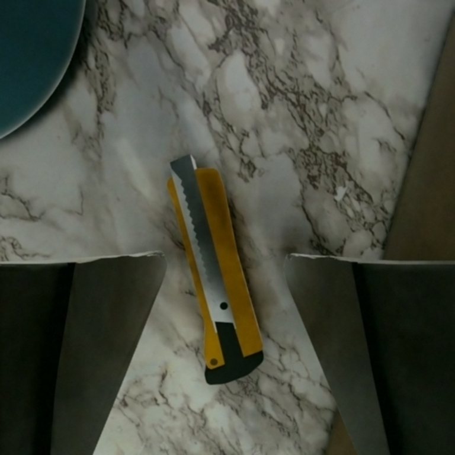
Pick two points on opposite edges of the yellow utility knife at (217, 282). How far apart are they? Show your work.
True span ≈ 12.9 cm
Edge pixels: (193, 159), (237, 379)
Span in the image = √((237 - 193)² + (379 - 159)²) = 224 px
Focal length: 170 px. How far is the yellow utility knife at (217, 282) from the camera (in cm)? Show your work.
Distance = focal length · true span / span in the image = 170 · 12.9 / 224 = 9.8 cm
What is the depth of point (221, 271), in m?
0.091
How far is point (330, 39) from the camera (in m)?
0.092
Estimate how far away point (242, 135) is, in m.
0.098
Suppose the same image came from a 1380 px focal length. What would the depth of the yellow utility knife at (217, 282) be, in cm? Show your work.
Distance = focal length · true span / span in the image = 1380 · 12.9 / 224 = 79.5 cm
